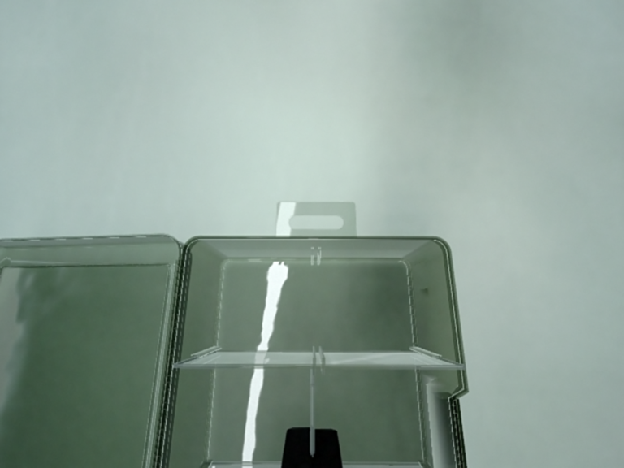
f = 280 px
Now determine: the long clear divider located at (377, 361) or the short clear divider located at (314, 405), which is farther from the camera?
The long clear divider.

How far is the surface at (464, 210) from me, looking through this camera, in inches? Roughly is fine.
7 inches.

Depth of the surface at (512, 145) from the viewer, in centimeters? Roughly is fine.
18 centimeters.

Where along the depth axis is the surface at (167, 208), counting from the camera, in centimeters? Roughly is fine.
17 centimeters.

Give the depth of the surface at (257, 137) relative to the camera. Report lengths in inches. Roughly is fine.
7 inches.

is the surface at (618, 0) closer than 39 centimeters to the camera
Yes.

